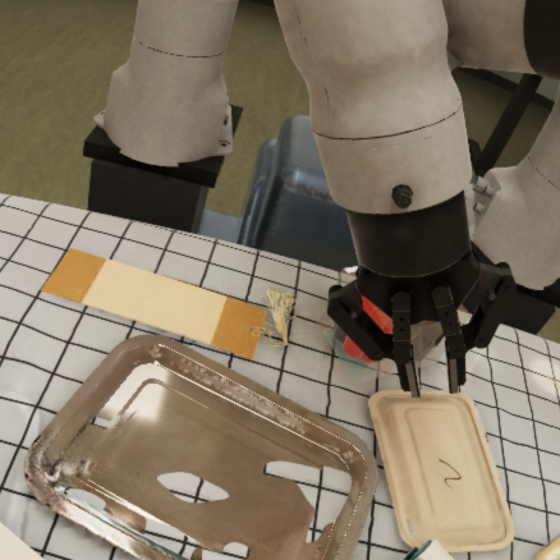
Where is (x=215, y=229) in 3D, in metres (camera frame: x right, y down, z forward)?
(-0.134, -0.107, 1.256)

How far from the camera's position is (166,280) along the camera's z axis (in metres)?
0.58

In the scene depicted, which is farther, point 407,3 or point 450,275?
point 450,275

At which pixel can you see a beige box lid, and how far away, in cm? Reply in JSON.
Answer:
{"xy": [422, 478], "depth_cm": 49.0}

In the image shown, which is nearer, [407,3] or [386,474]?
[407,3]

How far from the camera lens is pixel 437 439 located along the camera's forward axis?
527 mm

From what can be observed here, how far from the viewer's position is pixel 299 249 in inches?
32.38

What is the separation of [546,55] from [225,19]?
433 millimetres

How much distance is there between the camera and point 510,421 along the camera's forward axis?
58.6cm

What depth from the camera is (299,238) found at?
0.81m

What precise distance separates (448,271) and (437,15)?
16.4 cm

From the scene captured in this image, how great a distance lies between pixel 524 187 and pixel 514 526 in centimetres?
42.1

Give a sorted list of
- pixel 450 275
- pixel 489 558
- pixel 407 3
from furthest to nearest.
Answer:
1. pixel 489 558
2. pixel 450 275
3. pixel 407 3

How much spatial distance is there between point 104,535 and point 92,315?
0.22 metres

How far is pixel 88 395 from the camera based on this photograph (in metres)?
0.45

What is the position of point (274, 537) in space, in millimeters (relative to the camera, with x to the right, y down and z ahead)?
(-3, 191, 416)

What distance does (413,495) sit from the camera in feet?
1.56

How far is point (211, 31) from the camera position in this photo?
625mm

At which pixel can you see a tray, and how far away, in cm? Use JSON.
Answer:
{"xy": [223, 428], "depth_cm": 47.5}
